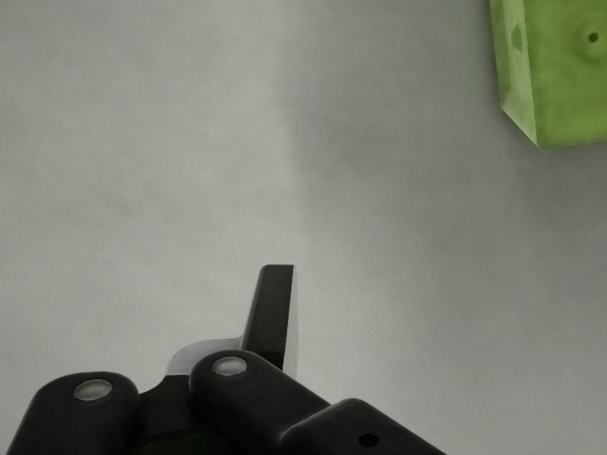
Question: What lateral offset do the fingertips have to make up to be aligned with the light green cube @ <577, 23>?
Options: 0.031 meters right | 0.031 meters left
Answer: 0.031 meters right

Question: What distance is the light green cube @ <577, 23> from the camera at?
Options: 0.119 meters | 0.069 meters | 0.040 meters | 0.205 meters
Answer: 0.205 meters

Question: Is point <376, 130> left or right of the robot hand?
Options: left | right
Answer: left

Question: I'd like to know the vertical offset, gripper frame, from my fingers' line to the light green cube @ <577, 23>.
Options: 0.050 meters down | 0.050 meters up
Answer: 0.050 meters up

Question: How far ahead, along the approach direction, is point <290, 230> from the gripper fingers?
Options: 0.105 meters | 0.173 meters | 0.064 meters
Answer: 0.105 meters

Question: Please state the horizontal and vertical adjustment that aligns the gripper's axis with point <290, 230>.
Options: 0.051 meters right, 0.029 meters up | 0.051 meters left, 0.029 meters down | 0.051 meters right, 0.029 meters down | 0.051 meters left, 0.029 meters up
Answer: 0.051 meters left, 0.029 meters down

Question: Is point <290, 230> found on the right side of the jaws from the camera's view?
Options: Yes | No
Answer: No

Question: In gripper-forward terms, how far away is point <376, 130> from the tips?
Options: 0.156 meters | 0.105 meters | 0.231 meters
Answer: 0.105 meters

